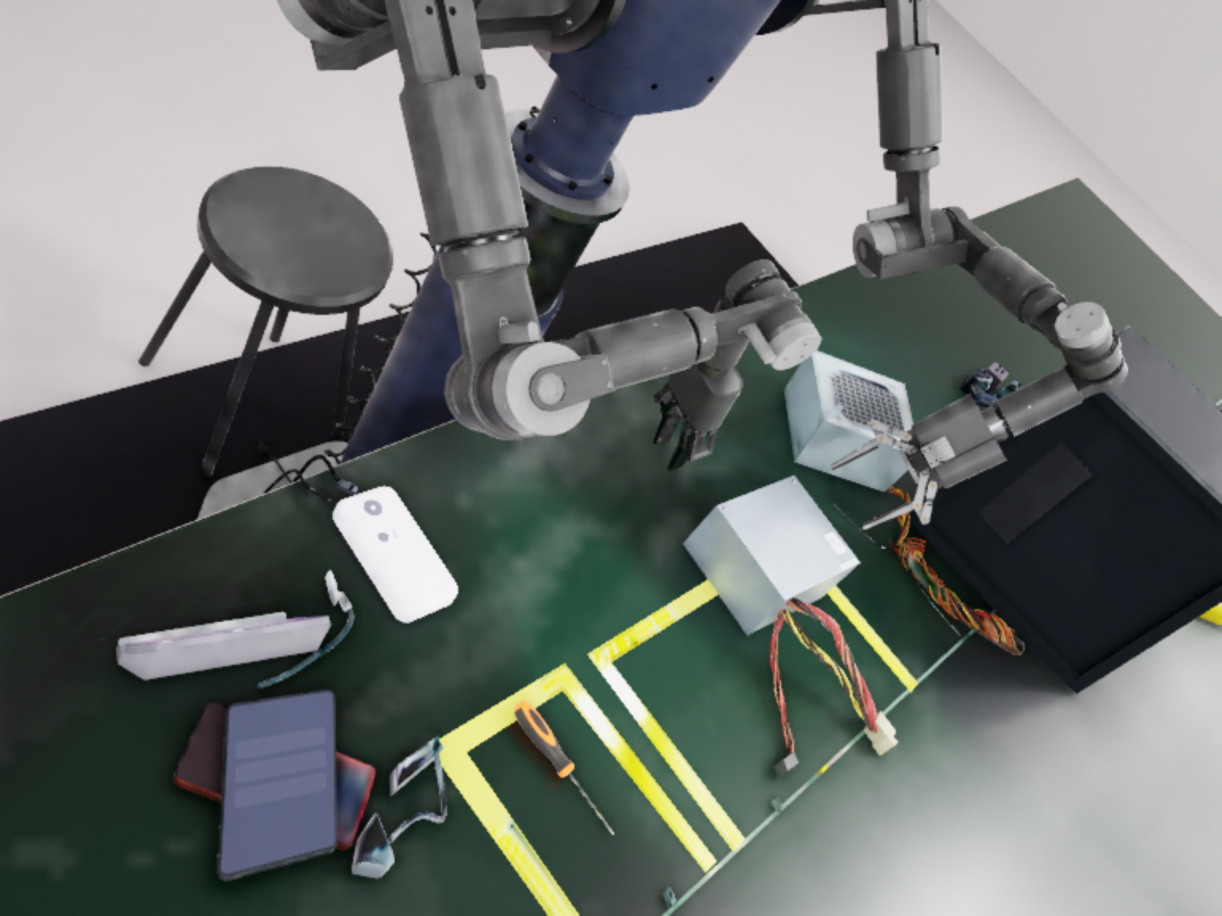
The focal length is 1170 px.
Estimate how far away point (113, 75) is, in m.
2.626
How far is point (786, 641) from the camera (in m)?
1.444
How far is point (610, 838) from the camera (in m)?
1.175
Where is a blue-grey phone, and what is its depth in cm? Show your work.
Location: (287, 815)
Edge pixels: (276, 696), (276, 866)
Apparent size = 866 - 696 = 170 px
Actual size ≈ 15.6 cm
Depth = focal length · actual size / apparent size = 1170 · 15.6 / 170 = 107.4 cm
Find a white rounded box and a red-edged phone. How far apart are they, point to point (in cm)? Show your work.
White rounded box: at (411, 563), depth ≈ 123.6 cm
Red-edged phone: at (206, 752), depth ≈ 103.6 cm
Offset in the image plane ≈ 21.0 cm
Depth offset = 123.6 - 103.6 = 20.0 cm
Total distance = √(offset in the image plane² + depth offset²) = √(21.0² + 20.0²) = 29.0 cm
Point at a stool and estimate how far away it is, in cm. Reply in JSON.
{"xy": [290, 264], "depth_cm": 186.6}
